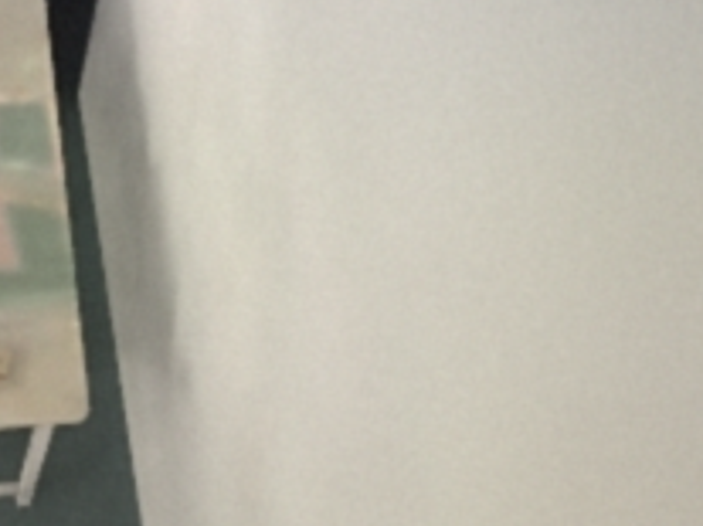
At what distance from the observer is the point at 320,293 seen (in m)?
1.37

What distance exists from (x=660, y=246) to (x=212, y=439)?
119.8 centimetres

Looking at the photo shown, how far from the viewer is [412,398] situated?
3.788 feet

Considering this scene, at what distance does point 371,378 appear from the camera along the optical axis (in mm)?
1245

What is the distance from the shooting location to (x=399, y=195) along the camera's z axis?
1.15 metres

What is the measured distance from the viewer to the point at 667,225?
77.8 cm

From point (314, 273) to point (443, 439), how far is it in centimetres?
33.7

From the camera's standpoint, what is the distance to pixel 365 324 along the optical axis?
4.104 feet

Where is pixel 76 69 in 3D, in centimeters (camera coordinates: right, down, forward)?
(-62.2, -44.0, 278.6)

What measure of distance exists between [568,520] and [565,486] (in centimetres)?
2.4

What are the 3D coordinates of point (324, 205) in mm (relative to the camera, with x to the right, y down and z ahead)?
(-30, -61, 1334)

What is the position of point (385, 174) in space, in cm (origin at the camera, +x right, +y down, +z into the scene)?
(3.0, -8.1, 117.3)

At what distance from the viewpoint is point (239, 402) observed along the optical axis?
5.639 ft

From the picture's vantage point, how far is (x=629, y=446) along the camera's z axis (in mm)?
834

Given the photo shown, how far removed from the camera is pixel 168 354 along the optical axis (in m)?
2.14

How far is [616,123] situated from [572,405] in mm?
201
